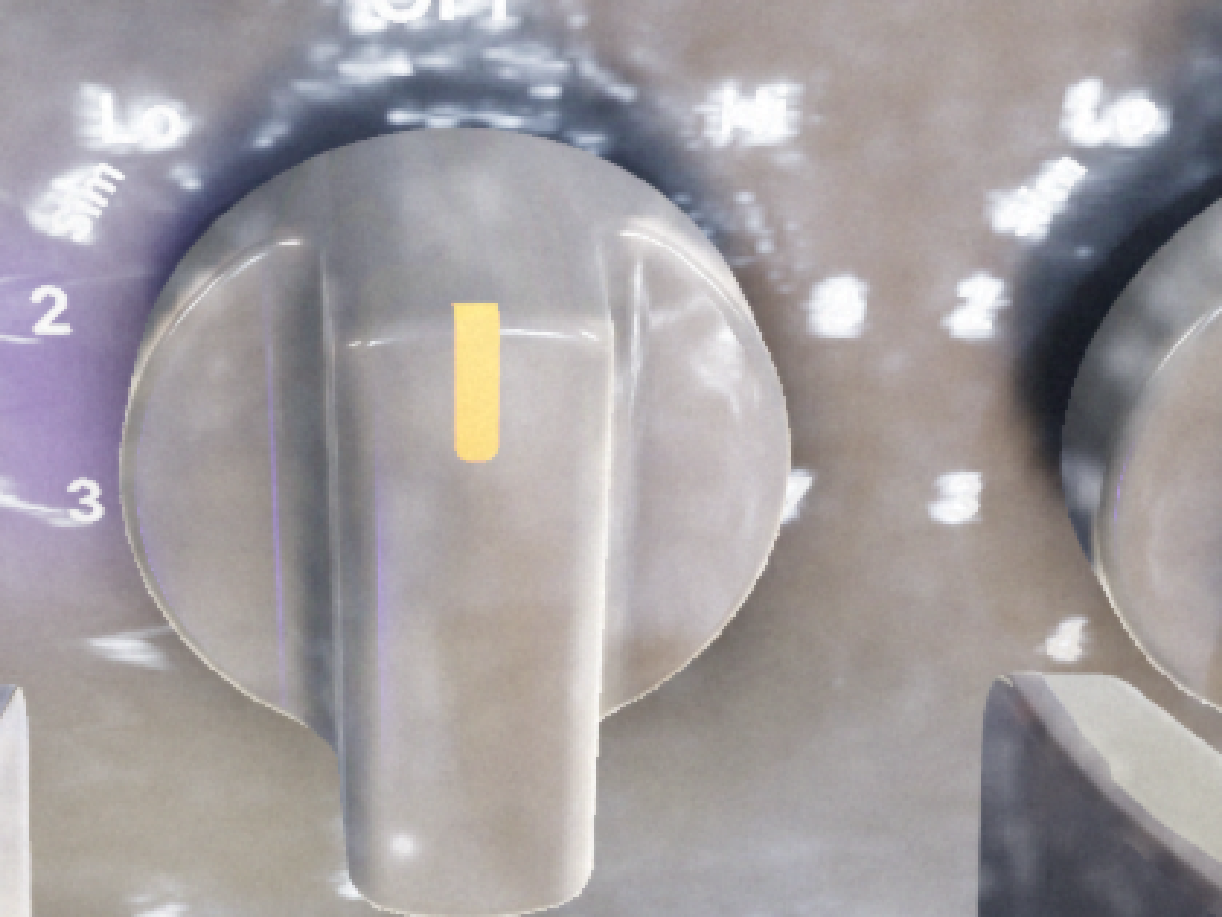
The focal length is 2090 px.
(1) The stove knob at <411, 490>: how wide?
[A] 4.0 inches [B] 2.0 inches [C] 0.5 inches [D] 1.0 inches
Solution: [B]
